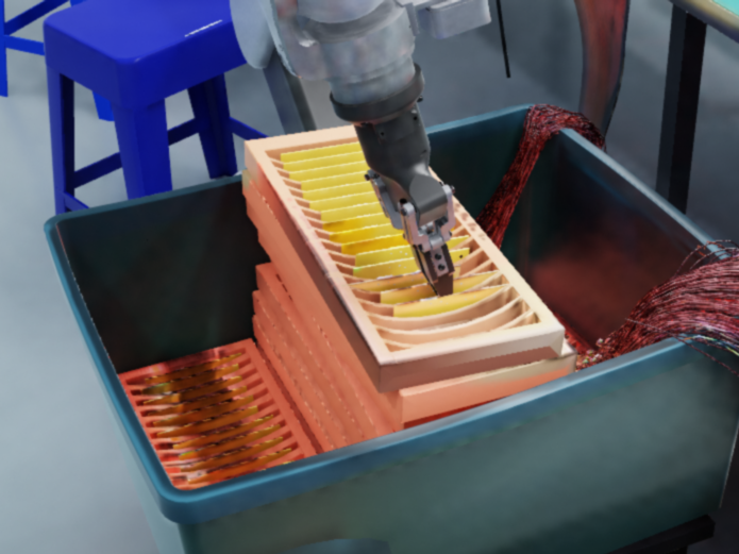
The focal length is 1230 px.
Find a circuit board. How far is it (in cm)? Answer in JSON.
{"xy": [412, 306], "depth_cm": 97.6}
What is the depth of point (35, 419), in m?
1.906
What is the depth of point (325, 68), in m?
0.857
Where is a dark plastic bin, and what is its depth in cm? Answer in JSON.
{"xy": [612, 433], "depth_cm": 100.8}
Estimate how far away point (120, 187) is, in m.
2.460
